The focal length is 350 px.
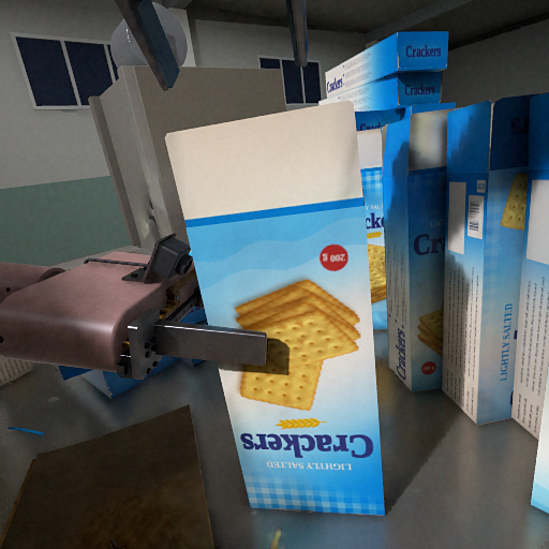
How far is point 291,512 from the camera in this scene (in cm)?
28.8

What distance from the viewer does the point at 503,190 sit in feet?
0.93

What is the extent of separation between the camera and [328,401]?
0.24 metres

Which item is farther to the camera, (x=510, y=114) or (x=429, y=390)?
(x=429, y=390)

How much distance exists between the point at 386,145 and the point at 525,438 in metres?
0.32

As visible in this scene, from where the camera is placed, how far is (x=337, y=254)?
8.21 inches

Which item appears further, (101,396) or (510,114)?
(101,396)

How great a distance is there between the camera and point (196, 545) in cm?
26.6

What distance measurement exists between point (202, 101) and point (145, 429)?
1791 mm

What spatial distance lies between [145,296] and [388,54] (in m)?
0.61

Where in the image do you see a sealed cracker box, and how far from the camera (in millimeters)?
(428, 55), 602 millimeters

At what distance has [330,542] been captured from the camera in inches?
10.29

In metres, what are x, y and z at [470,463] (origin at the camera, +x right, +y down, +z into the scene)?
(0.175, 0.169, 0.309)

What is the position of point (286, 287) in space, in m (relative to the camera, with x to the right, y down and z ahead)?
(0.008, 0.009, 0.221)

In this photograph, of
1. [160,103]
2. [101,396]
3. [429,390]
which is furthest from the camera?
[160,103]

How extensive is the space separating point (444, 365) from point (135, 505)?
34.0 centimetres

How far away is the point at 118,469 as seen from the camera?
34.8 centimetres

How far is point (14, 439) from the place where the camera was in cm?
41.7
